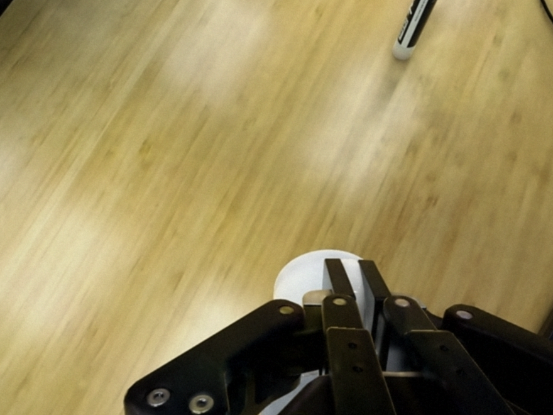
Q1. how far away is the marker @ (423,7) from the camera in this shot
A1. 28.7 cm.

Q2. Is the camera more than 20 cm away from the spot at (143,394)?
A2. No.

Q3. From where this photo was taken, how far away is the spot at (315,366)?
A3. 12.1 cm.

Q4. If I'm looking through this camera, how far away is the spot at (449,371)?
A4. 8.5 cm.

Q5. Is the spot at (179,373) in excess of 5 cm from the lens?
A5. Yes.

